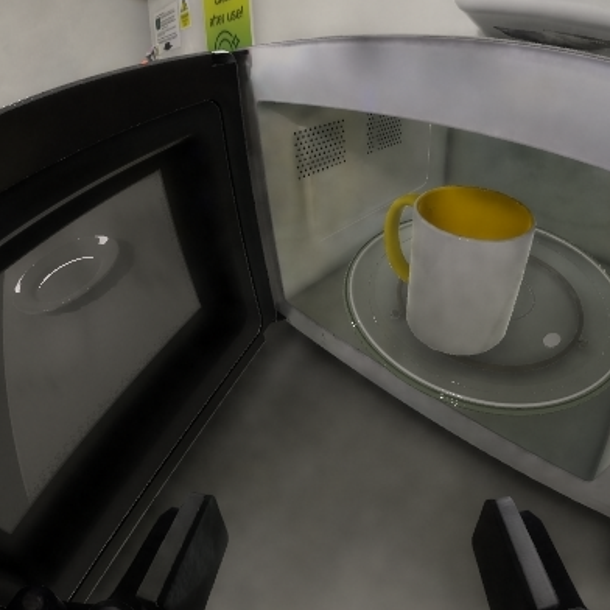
From the glass turntable plate at pixel (x=551, y=344) to the white mug at pixel (x=481, y=237) it is 102 millimeters.
The distance from the surface at (x=52, y=108) to the surface at (x=38, y=109) is 7 millimeters.
The glass turntable plate at pixel (x=551, y=344) sits 230 millimeters from the camera.
Of the pair the surface at (x=326, y=8) and the white mug at pixel (x=481, y=237), the one farther out is the surface at (x=326, y=8).
Looking at the surface at (x=299, y=255) and the surface at (x=514, y=226), what sits nearer the lens is the surface at (x=514, y=226).
